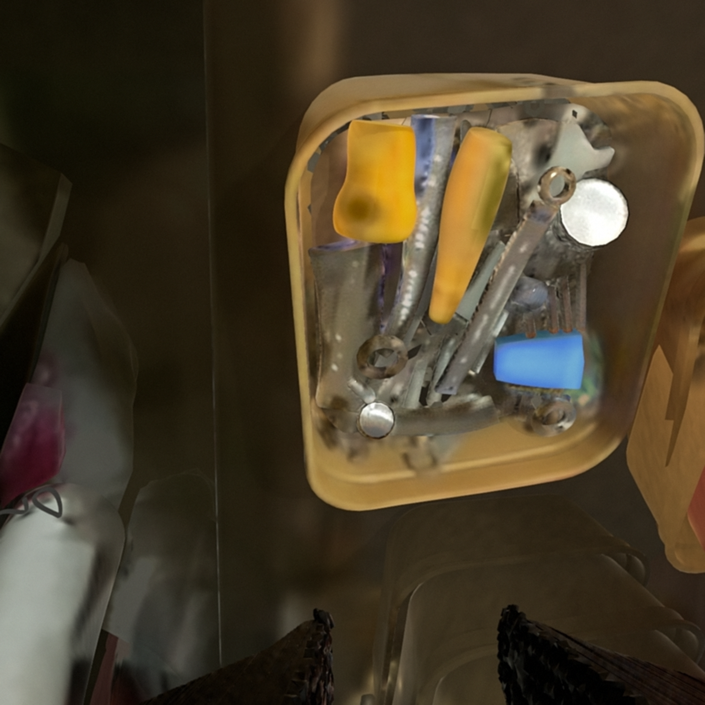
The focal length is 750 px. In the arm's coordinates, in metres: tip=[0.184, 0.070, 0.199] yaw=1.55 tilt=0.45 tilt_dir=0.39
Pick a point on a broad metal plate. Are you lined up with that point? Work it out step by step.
Broad metal plate: pixel (350, 279)
Going straight down, the gripper lands at: (303, 276)
Error right in the picture ≈ 0.020 m
Error up in the picture ≈ -0.012 m
Picture right, in the arm's axes = (cos(yaw), sin(yaw)) = (cos(1.55), sin(1.55)) = (0.021, 1.000)
Picture up, in the arm's axes = (-sin(yaw), cos(yaw)) = (-1.000, 0.021)
Move = error right × picture right + error up × picture up = 0.020 × (0.021, 1.000) + (-0.012) × (-1.000, 0.021) = (0.012, 0.020) m
Goal = tip + move = (0.184, 0.070) + (0.012, 0.020) = (0.196, 0.090) m
Length of the move = √(0.012² + 0.020²) = 0.023 m
Lined up (within 0.02 m)? 0.023 ≥ 0.02, so no
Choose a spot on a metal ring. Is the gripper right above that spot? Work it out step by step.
Metal ring: pixel (394, 341)
Going straight down, the gripper lands at: (303, 276)
Error right in the picture ≈ 0.038 m
Error up in the picture ≈ -0.038 m
Picture right, in the arm's axes = (cos(yaw), sin(yaw)) = (cos(1.55), sin(1.55)) = (0.021, 1.000)
Picture up, in the arm's axes = (-sin(yaw), cos(yaw)) = (-1.000, 0.021)
Move = error right × picture right + error up × picture up = 0.038 × (0.021, 1.000) + (-0.038) × (-1.000, 0.021) = (0.039, 0.037) m
Goal = tip + move = (0.184, 0.070) + (0.039, 0.037) = (0.223, 0.107) m
Length of the move = √(0.039² + 0.037²) = 0.054 m
Lined up (within 0.02 m)? 0.054 ≥ 0.02, so no
